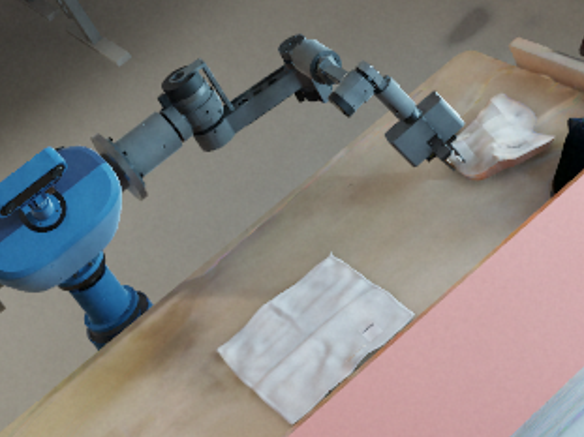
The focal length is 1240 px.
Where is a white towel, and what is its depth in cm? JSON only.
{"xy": [286, 331], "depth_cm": 240.3}
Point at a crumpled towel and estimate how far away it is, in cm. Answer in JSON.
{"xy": [481, 139], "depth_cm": 256.2}
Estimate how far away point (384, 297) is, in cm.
235.2
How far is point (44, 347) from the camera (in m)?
4.007
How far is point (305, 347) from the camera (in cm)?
233.0
